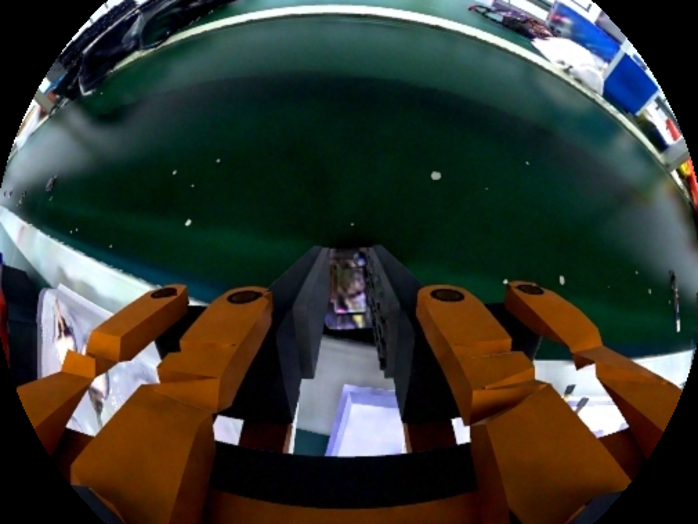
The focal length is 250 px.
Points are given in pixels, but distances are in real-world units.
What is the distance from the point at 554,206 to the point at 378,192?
0.139 meters

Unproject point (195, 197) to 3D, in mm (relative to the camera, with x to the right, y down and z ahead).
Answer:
(-104, -44, 140)

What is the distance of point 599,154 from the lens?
0.521ft

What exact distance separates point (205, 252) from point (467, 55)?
331 mm

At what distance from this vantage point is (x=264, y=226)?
13.3cm

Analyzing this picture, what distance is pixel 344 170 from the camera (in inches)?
5.61

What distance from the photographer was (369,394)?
3.92 inches

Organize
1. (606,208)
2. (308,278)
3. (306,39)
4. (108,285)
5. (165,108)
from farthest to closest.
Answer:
(306,39)
(165,108)
(606,208)
(108,285)
(308,278)

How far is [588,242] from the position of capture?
0.424 feet

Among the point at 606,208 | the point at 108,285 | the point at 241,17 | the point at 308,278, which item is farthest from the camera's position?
the point at 241,17

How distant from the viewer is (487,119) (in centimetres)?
15.9

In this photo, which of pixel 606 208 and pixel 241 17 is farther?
pixel 241 17

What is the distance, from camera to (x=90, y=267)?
4.72 inches

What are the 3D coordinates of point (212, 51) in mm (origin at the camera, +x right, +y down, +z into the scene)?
(-183, -281, 207)

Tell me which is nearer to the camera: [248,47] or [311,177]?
[311,177]

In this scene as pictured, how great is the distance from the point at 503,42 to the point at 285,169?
383 mm

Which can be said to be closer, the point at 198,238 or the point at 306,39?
the point at 198,238

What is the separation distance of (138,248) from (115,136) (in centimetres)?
19.8

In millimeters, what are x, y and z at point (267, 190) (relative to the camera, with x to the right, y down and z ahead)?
(-50, -44, 140)

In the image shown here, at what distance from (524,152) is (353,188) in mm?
147

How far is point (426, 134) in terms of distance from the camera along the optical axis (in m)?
0.151

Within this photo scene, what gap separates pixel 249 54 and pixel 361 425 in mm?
343

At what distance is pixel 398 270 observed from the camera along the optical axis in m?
0.070
